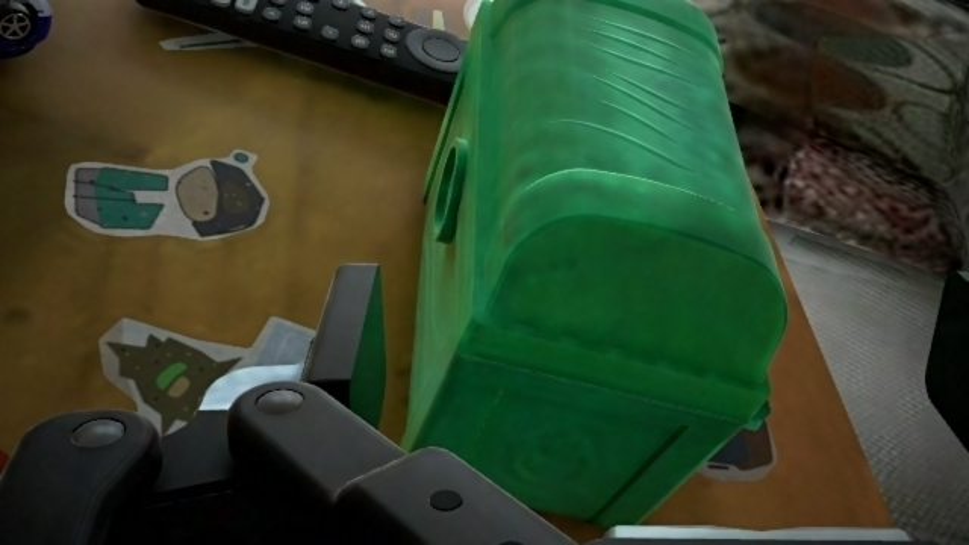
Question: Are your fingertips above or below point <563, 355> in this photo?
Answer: Above

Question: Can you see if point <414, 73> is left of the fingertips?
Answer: Yes

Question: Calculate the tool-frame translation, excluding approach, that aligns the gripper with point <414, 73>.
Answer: Left: 5.5 cm / down: 1.9 cm

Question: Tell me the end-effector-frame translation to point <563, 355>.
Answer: Left: 0.9 cm / down: 4.0 cm / forward: 5.0 cm

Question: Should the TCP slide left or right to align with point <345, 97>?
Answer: Left

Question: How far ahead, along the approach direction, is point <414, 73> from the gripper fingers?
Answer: Roughly 22.6 cm

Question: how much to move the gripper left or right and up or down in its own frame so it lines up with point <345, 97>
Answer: Left: 8.1 cm / down: 2.8 cm

